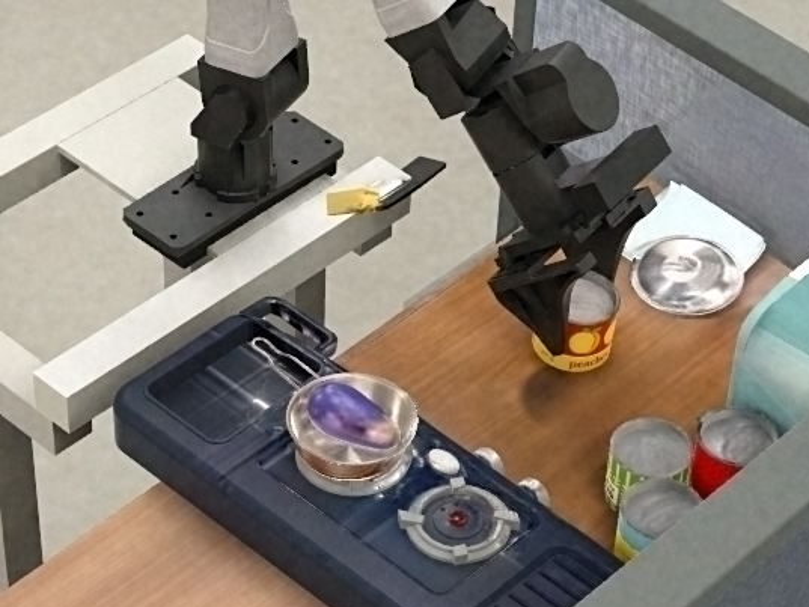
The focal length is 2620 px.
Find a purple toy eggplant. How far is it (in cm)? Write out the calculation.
Location: (366, 422)
Edge pixels: (310, 396), (399, 440)
Size in pixels = √((399 - 310)² + (440 - 396)²) = 99 px
Actual size ≈ 7.3 cm
Distance = focal length × actual size / size in pixels = 2620 × 7.3 / 99 = 193.2 cm
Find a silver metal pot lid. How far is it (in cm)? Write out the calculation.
Location: (680, 273)
Edge pixels: (629, 274), (743, 274)
Size in pixels = 743 - 629 = 114 px
Actual size ≈ 9.6 cm
Distance = focal length × actual size / size in pixels = 2620 × 9.6 / 114 = 220.6 cm
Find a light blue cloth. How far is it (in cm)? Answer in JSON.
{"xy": [695, 219], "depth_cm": 224.0}
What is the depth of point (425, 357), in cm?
210.7
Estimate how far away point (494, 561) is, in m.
1.897
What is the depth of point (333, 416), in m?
1.930
